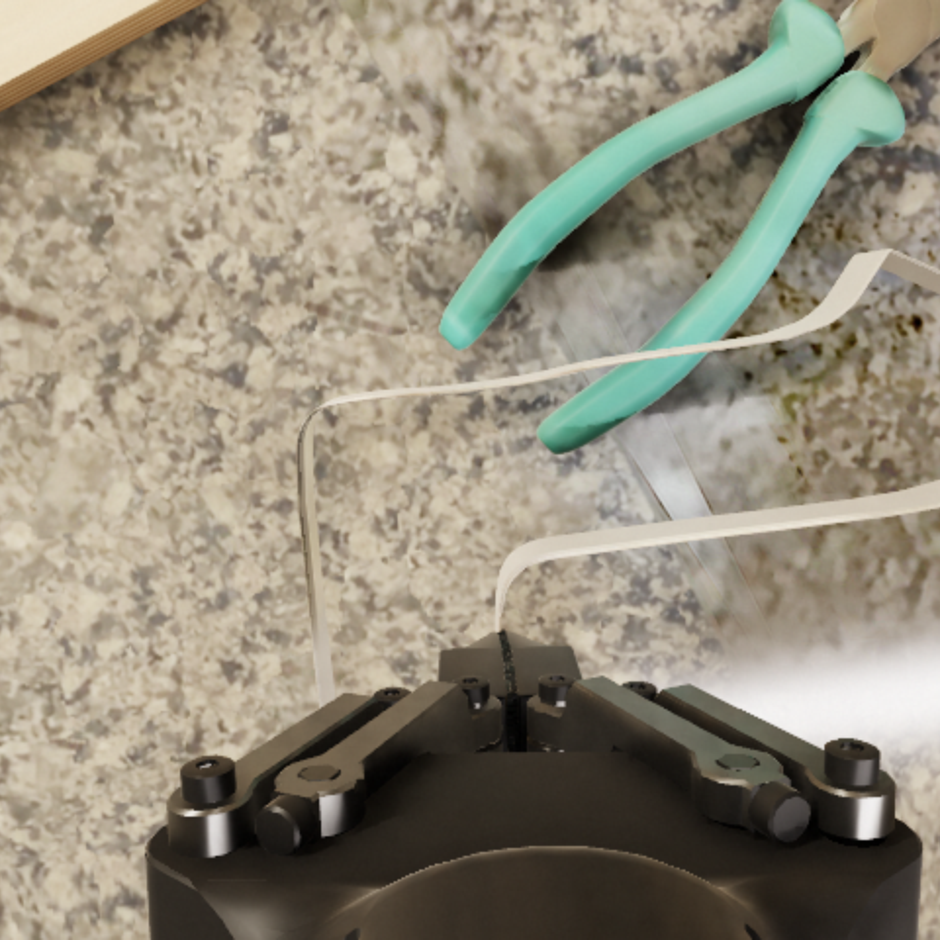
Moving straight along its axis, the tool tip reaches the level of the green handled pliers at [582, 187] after 3.6 cm.
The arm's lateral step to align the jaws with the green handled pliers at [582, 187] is 2.2 cm right.
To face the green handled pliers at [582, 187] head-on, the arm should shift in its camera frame up.
